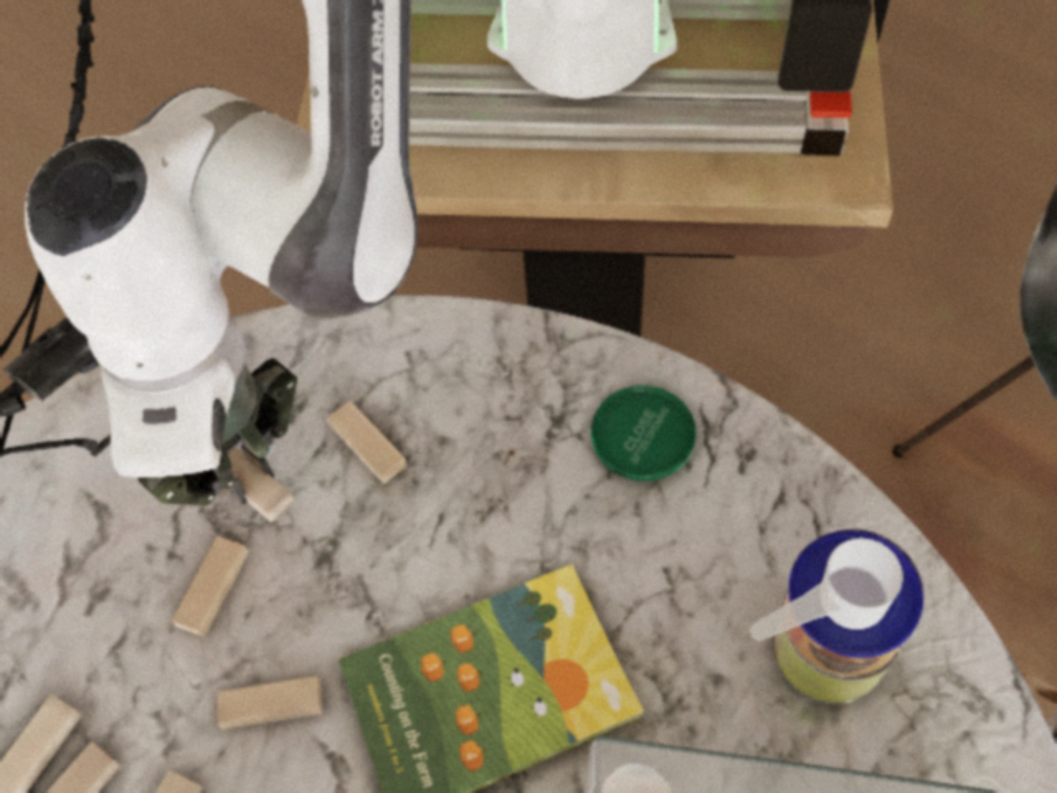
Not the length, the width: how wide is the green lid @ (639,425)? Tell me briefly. Something like 8.6 centimetres.
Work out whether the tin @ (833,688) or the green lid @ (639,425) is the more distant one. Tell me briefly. The green lid is deeper.
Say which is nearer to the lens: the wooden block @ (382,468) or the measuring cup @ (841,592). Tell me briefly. It's the measuring cup.
